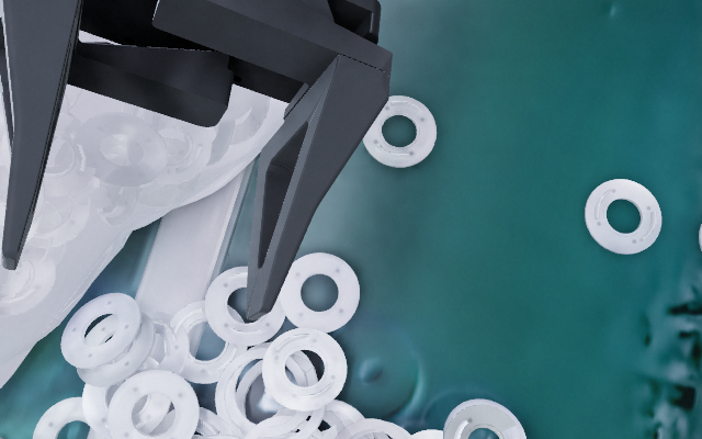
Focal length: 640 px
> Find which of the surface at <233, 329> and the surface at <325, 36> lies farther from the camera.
The surface at <233, 329>.
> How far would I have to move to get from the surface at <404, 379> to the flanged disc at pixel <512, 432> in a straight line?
6.5 cm.
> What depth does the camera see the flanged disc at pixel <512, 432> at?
35.2 cm.
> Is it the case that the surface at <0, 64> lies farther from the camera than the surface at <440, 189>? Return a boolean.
False
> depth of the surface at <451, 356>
36.8 cm.
